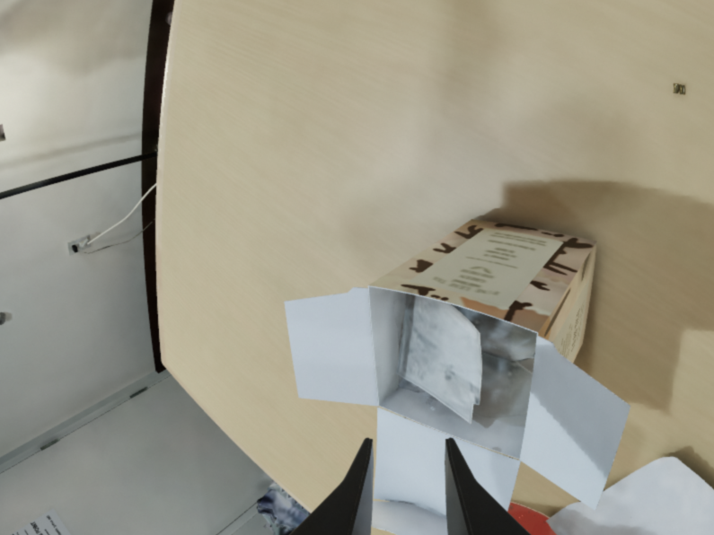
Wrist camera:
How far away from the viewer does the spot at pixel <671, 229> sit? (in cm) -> 21.2cm
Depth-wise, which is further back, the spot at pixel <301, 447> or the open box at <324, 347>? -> the spot at pixel <301, 447>
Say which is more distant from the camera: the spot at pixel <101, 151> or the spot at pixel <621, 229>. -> the spot at pixel <101, 151>
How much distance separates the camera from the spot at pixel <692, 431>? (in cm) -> 23.8cm
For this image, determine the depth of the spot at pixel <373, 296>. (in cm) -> 21.9cm
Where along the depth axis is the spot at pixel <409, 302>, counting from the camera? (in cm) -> 23.6cm
